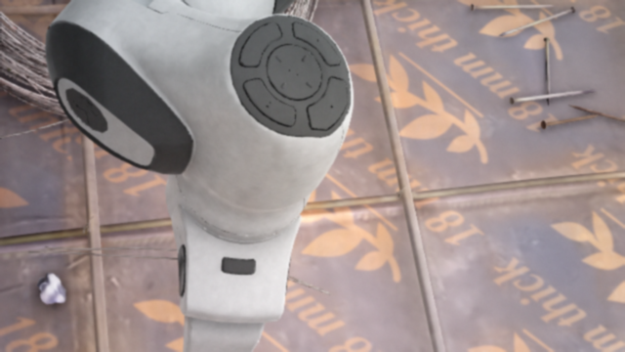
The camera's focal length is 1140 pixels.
Input: Could you check which is nearer to the camera, the small crumpled scrap at (54,290) or the silver-grey nail at (511,102)?
A: the small crumpled scrap B: the silver-grey nail
Output: A
Input: If I'm looking through this camera, how far away is the wire coil at (18,46)?
A: 0.65 m B: 1.08 m
Output: B
Input: What's the camera's distance to pixel (477,68)?
A: 1.27 m B: 1.89 m
Output: A
